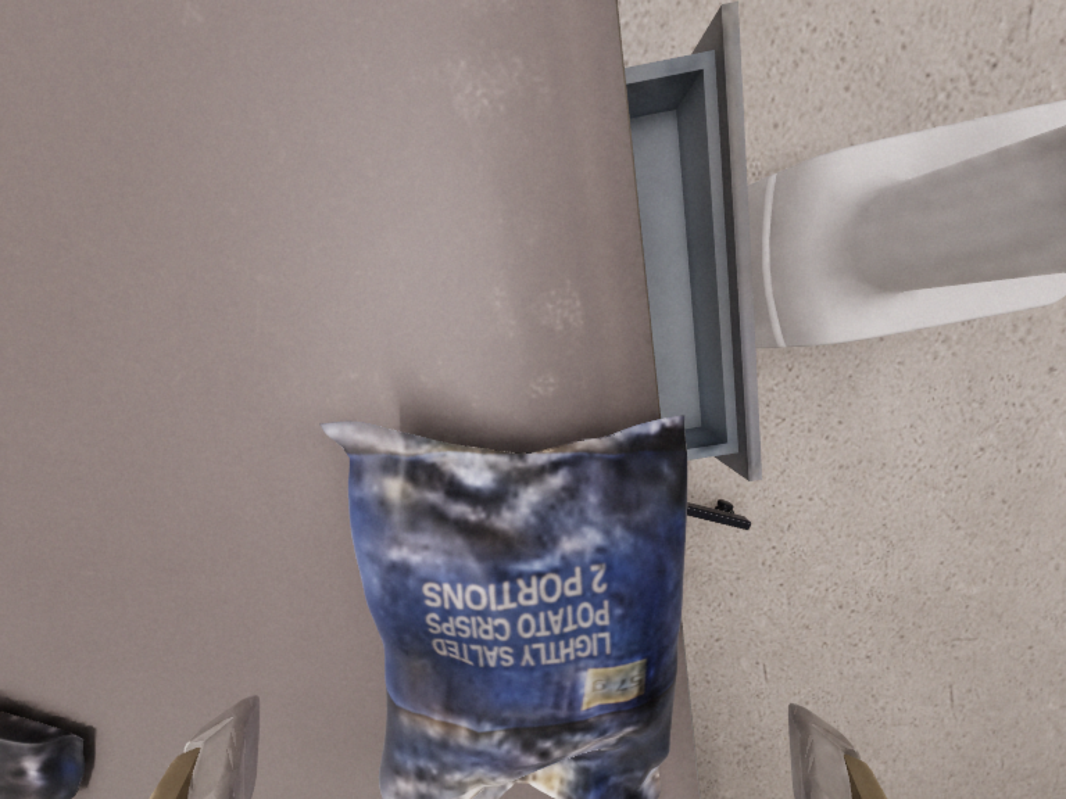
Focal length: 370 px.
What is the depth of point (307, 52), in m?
0.132
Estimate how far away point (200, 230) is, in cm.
14.5
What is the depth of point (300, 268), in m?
0.147
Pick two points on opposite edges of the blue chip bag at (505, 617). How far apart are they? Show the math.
Real span ≈ 12.4 cm
Edges: (503, 451), (509, 787)
Span in the image = sqrt((509 - 503)^2 + (787 - 451)^2) = 336 px
